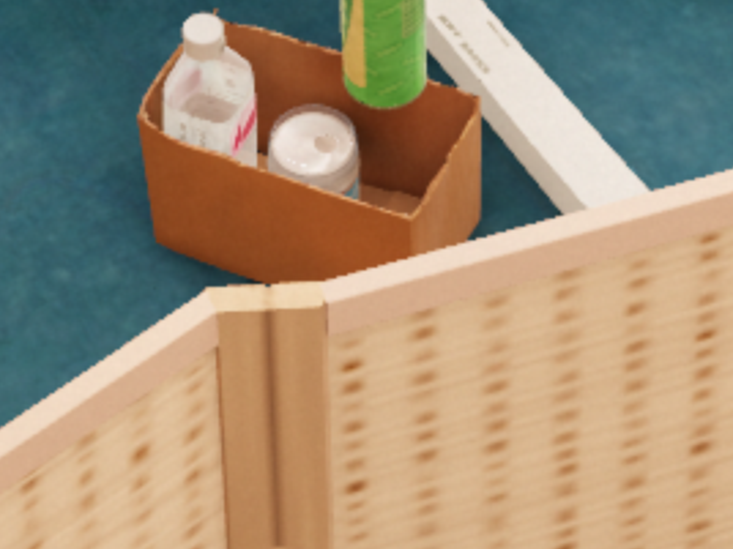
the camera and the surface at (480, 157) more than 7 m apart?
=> No
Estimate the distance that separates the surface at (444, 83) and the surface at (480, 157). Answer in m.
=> Roughly 0.16 m
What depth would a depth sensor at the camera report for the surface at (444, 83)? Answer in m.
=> Roughly 4.45 m
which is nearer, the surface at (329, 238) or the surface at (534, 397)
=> The surface at (534, 397)
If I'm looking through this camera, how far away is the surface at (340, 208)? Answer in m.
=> Roughly 4.20 m
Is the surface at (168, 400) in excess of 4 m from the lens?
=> No
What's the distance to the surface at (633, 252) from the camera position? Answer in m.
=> Roughly 3.11 m
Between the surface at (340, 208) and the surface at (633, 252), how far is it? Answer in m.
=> Roughly 1.10 m
